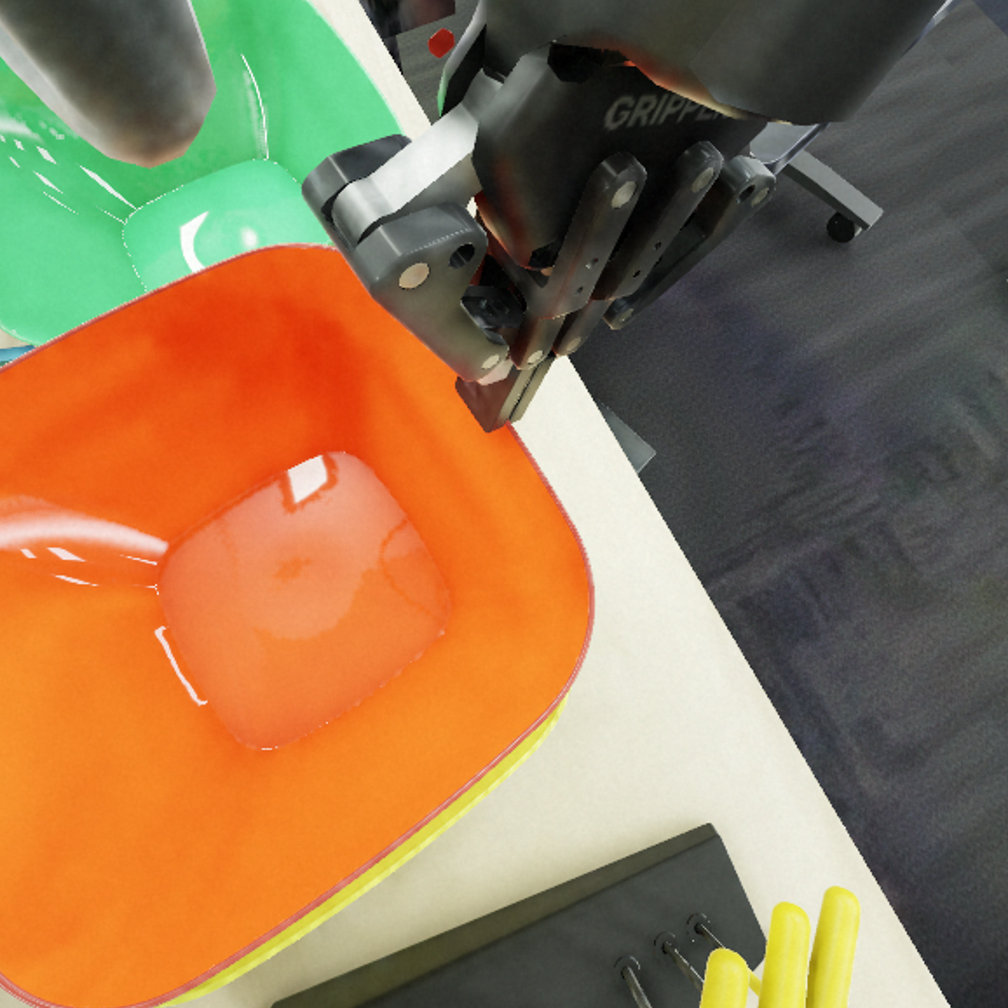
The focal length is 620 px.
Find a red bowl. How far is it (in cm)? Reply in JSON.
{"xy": [262, 708], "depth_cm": 24.9}
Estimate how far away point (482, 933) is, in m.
0.241
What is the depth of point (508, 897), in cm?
26.5
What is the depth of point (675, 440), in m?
1.294
